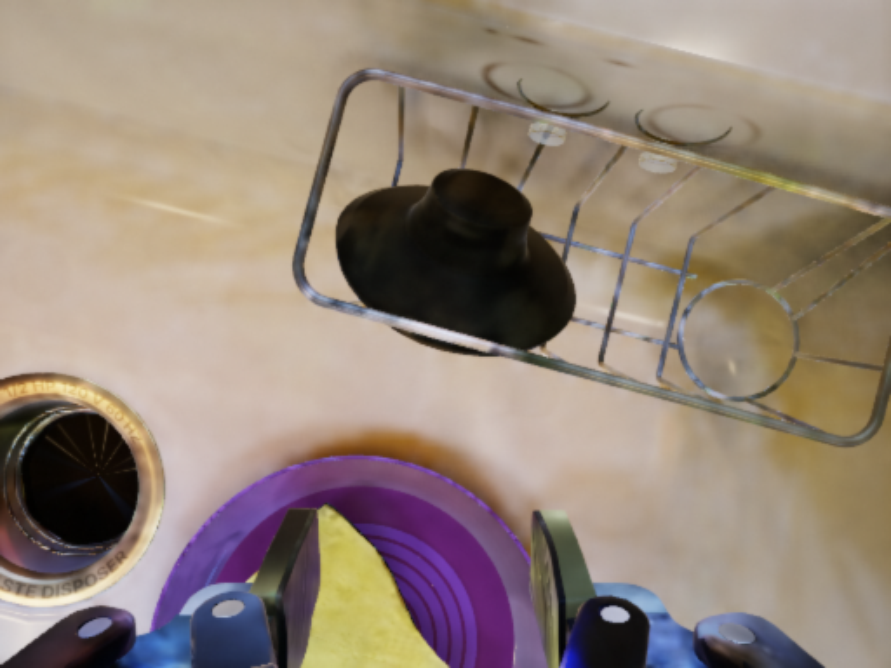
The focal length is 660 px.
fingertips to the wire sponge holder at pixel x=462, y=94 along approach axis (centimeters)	5.0
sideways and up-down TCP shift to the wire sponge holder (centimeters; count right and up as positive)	0.9, 11.2
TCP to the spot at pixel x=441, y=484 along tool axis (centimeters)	15.0
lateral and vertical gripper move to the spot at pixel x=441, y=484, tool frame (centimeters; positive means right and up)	0.2, -5.0
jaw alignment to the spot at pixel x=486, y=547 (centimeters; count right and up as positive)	2.4, -8.4
